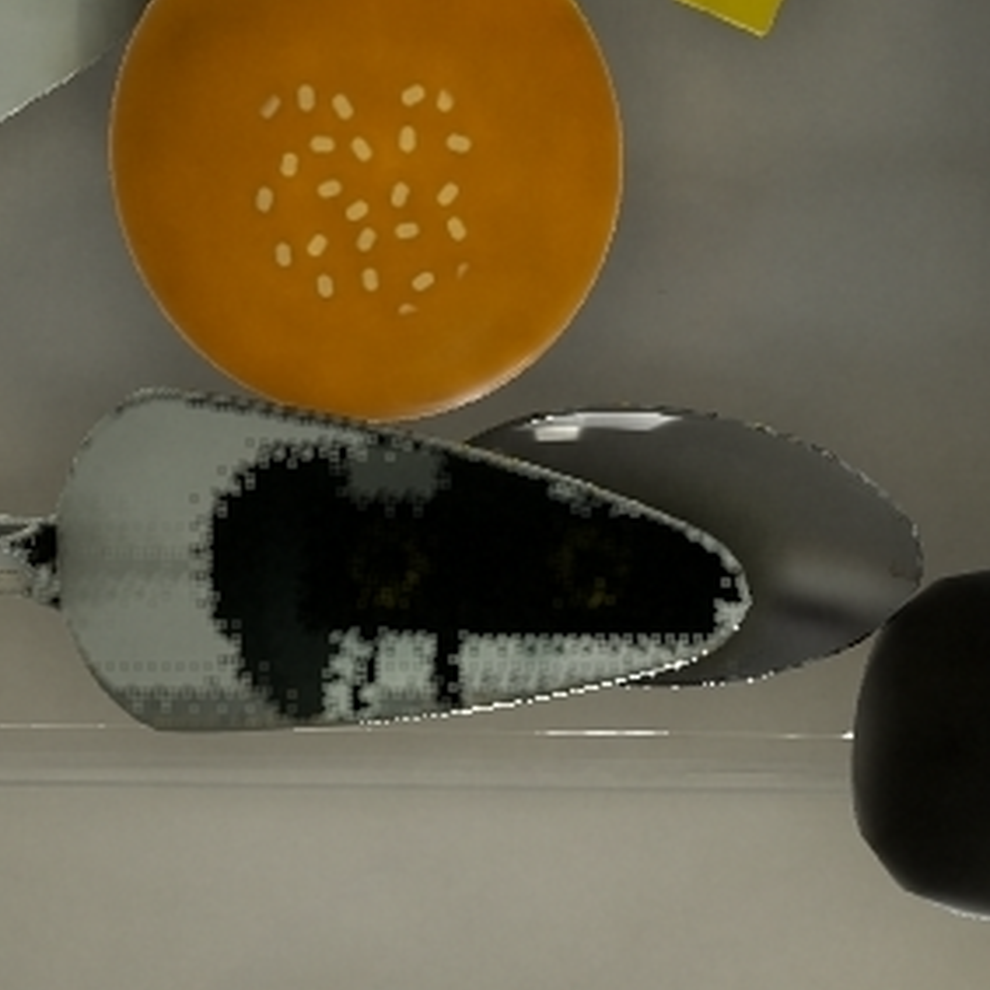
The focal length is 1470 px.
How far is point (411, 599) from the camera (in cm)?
19.6
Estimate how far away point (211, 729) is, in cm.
20.4
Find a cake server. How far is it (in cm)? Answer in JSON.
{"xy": [358, 533], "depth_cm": 19.3}
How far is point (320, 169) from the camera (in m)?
0.167
